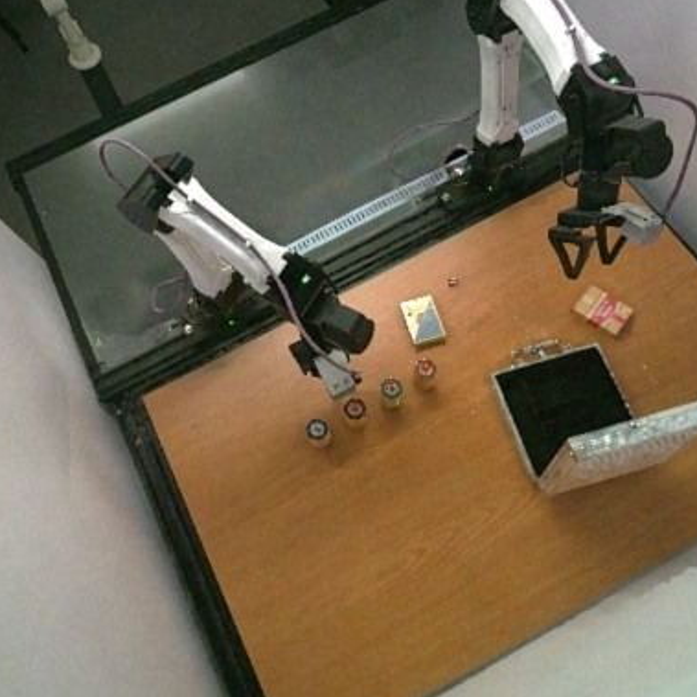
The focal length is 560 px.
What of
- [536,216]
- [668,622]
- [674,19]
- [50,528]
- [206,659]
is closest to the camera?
[50,528]

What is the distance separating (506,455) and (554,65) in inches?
24.94

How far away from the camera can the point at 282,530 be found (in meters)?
1.000

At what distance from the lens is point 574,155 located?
1.265 metres

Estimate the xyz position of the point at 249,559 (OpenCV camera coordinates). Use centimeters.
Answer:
(-17.9, 38.0, 98.3)

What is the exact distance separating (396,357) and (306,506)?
1.102 feet

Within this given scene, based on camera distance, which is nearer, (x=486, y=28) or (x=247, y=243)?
(x=247, y=243)

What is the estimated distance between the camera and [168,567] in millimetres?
1006

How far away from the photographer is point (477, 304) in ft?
3.764

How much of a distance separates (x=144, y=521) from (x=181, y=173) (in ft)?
2.100

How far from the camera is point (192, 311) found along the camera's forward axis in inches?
44.70

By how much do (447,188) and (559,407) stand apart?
1.673 ft

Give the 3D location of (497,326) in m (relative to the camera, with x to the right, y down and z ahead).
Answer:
(0.291, -0.043, 1.129)

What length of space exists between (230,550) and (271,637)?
160 millimetres

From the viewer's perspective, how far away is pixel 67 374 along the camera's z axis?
3.314ft

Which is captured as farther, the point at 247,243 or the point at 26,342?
the point at 26,342

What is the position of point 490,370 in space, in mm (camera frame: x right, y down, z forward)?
(270, 43, 1098)

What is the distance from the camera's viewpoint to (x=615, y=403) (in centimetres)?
105.1

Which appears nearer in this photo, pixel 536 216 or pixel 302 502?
pixel 302 502

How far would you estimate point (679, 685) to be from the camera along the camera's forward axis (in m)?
0.554

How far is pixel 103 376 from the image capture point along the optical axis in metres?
1.123

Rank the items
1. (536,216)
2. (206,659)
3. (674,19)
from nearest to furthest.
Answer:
(206,659), (674,19), (536,216)

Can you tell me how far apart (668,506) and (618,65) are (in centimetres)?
71.2
